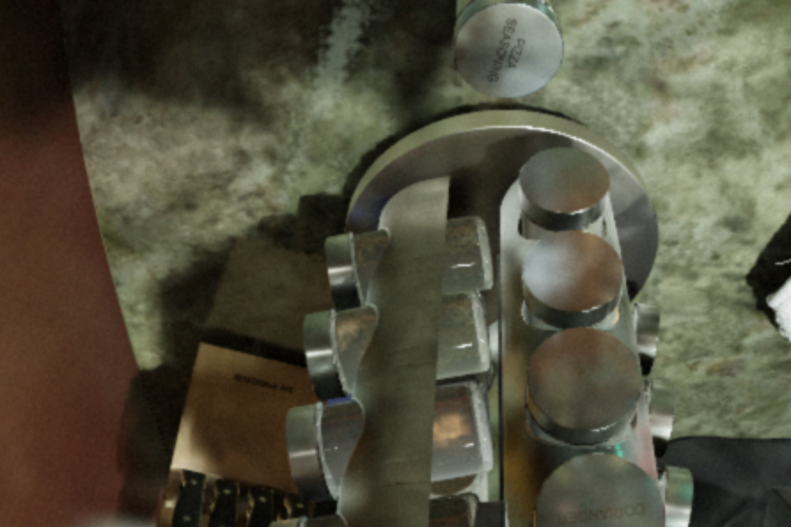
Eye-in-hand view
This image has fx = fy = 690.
In this image, the spot at pixel (302, 208) sits on the gripper's left.
Laterally, the spot at pixel (469, 78) lies away from the gripper tips by 44 mm to the left.
Relative to the camera, the spot at pixel (469, 78) sits at a depth of 260 mm.
Measured along the approach axis, the fingertips are short of the spot at pixel (302, 208) by 273 mm.
